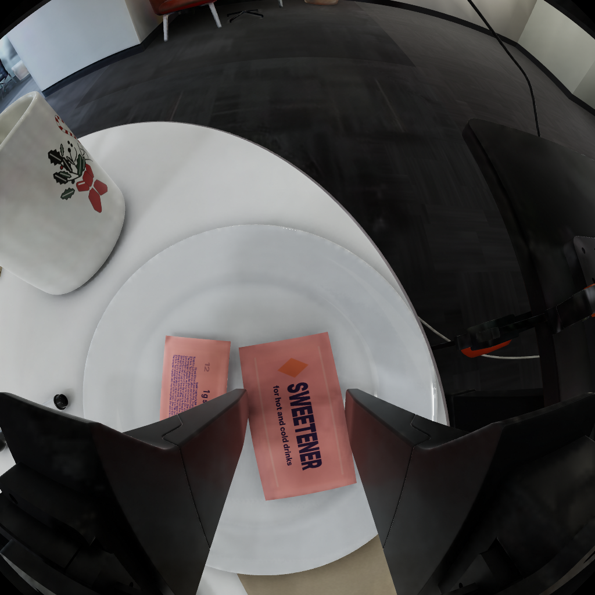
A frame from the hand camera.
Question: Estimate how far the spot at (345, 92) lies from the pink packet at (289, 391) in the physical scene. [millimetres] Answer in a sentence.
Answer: Measured in 3D, the distance from the pink packet at (289, 391) to the spot at (345, 92) is 1674 millimetres.

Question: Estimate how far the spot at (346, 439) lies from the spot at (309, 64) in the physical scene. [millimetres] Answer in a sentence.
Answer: Measured in 3D, the distance from the spot at (309, 64) to the spot at (346, 439) is 2012 millimetres.

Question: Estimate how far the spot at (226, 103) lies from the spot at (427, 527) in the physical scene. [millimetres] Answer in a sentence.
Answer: Measured in 3D, the distance from the spot at (427, 527) to the spot at (226, 103) is 1661 millimetres.

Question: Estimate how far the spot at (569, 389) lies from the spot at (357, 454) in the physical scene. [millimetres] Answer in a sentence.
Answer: Measured in 3D, the distance from the spot at (357, 454) to the spot at (569, 389) is 171 millimetres.

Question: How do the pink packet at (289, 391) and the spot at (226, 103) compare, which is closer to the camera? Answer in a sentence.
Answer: Looking at the pink packet at (289, 391) and the spot at (226, 103), the camera sits closer to the pink packet at (289, 391).

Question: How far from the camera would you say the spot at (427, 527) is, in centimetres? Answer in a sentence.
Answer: The spot at (427, 527) appears at a camera distance of 3.5 centimetres.

